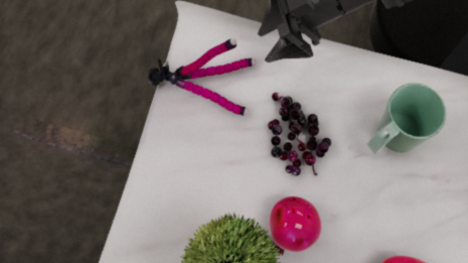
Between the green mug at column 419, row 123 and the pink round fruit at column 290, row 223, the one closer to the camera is the pink round fruit.
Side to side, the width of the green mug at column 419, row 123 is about 0.083 m.
